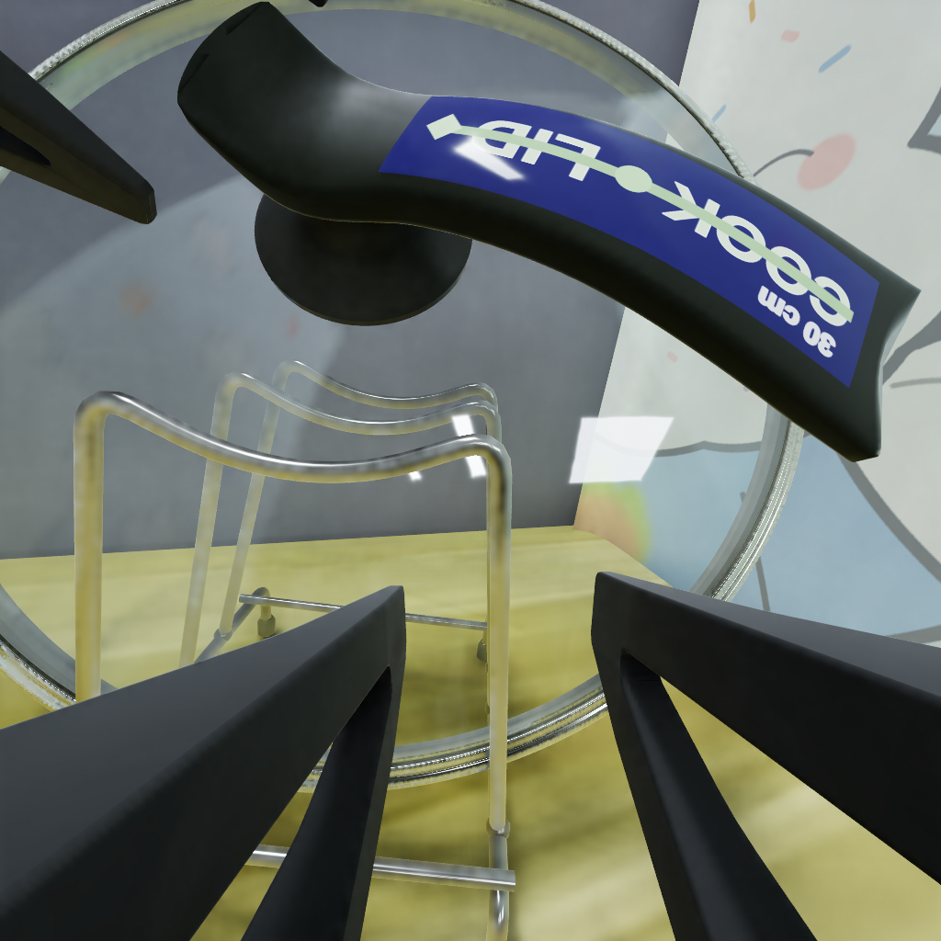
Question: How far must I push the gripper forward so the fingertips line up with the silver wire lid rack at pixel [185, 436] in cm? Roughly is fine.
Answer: 1 cm

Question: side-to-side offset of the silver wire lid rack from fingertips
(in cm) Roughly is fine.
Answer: Left: 6 cm

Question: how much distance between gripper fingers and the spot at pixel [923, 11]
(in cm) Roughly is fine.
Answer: 35 cm

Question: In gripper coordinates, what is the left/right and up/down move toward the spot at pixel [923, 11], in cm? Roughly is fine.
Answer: Right: 21 cm, then up: 20 cm

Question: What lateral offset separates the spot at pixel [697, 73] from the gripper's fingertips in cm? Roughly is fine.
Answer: Right: 15 cm

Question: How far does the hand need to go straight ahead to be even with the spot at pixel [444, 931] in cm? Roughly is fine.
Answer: 1 cm

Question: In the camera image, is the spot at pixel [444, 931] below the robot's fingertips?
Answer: Yes

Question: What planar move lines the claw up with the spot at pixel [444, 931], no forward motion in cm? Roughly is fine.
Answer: Left: 1 cm, then down: 11 cm

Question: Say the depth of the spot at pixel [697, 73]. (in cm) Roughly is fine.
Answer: 29 cm

